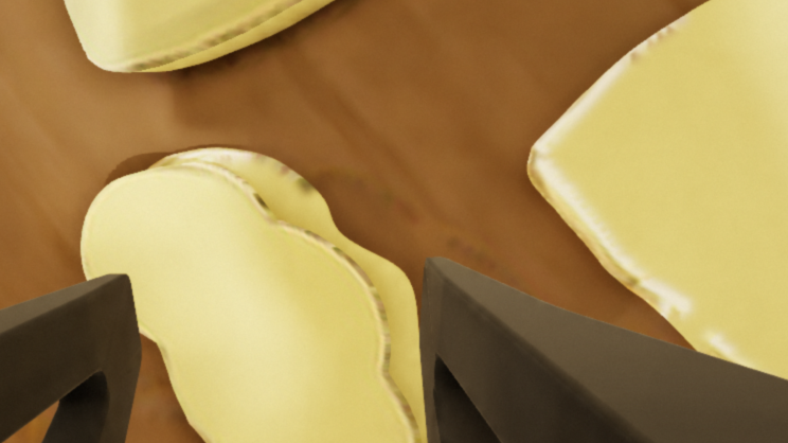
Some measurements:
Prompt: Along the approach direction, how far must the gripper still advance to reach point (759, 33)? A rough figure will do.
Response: Point (759, 33): 8 centimeters.

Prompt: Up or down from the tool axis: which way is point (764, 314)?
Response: The gripper should go down.

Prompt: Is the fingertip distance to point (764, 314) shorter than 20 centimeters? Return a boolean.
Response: True

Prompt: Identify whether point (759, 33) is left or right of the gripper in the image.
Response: Confirmed: right.

